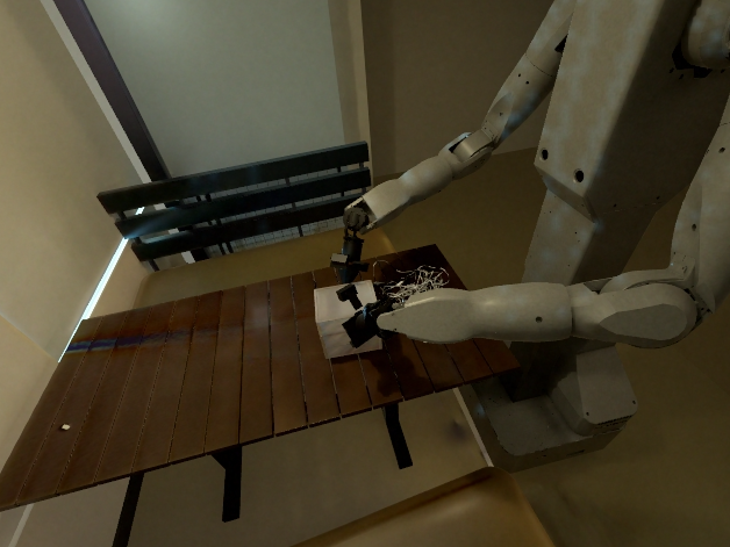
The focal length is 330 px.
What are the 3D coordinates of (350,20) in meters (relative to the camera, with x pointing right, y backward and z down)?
(-0.081, -1.815, -1.372)

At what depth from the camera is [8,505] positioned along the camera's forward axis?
748 mm

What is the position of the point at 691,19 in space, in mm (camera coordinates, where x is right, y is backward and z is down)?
(486, -501, -379)

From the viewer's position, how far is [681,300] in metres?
0.493

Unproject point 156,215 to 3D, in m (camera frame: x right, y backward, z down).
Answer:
(-1.078, -1.721, -0.299)

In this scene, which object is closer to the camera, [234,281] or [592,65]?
[592,65]

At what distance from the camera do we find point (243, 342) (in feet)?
3.494

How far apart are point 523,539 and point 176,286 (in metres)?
1.787

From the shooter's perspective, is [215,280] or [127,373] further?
[215,280]

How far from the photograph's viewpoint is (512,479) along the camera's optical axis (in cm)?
100.8

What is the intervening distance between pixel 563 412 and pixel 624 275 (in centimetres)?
94.9

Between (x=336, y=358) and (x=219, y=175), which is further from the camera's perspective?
(x=219, y=175)

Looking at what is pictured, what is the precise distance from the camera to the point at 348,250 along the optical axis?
955 millimetres

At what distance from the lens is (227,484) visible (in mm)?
1401

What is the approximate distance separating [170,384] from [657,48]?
50.82 inches

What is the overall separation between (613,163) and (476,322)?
0.415 meters

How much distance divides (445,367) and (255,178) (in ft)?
4.525

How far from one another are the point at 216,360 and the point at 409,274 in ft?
2.245

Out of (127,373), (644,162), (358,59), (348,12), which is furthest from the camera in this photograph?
(358,59)

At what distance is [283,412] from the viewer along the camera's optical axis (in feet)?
2.838

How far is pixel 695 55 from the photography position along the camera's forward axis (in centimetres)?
52.1

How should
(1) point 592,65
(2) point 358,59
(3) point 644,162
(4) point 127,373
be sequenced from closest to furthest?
1. (1) point 592,65
2. (3) point 644,162
3. (4) point 127,373
4. (2) point 358,59

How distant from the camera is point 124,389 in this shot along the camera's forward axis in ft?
3.137
